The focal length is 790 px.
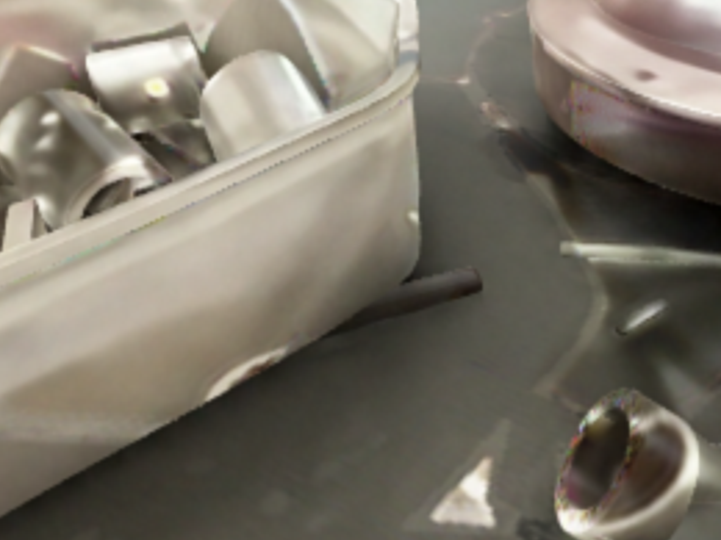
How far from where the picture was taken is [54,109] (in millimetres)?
219

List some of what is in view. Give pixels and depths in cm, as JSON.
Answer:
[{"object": "short metal cylinder", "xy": [128, 76], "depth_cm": 22.7}, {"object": "long ring spanner", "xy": [600, 491], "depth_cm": 11.6}]

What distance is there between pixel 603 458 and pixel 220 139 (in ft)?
0.42

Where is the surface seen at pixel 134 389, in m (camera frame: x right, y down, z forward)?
(-0.039, 0.021, 0.159)

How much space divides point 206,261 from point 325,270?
0.03 meters

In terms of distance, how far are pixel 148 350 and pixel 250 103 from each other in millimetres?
73

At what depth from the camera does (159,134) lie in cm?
24.6

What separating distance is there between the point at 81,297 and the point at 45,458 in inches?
1.30

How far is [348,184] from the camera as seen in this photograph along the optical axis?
0.528ft

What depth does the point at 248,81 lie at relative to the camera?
0.21 metres

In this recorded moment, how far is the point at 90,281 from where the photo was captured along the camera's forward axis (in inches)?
5.60

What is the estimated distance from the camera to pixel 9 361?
0.470 feet

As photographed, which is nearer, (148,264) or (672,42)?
(148,264)

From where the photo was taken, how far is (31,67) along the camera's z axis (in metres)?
0.24

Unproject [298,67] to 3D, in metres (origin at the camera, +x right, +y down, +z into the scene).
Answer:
(-0.015, -0.054, 0.213)

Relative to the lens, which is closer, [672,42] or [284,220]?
[284,220]

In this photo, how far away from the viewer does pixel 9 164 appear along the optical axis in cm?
22.0
